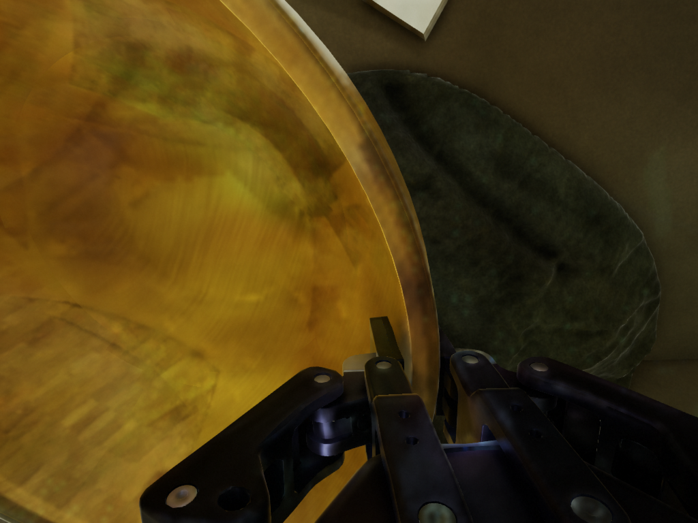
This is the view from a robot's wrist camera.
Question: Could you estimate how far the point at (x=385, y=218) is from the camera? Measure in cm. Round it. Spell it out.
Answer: Ten centimetres.

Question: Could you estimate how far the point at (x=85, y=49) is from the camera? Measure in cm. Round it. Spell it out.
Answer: Twenty centimetres.

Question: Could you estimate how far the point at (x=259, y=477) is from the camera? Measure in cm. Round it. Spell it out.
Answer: Eight centimetres.

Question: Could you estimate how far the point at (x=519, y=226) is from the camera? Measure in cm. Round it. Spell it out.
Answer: Thirty-three centimetres.

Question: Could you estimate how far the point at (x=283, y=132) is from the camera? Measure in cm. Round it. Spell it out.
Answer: Twenty-one centimetres.

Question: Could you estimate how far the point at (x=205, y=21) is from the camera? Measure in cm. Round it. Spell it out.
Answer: Sixteen centimetres.

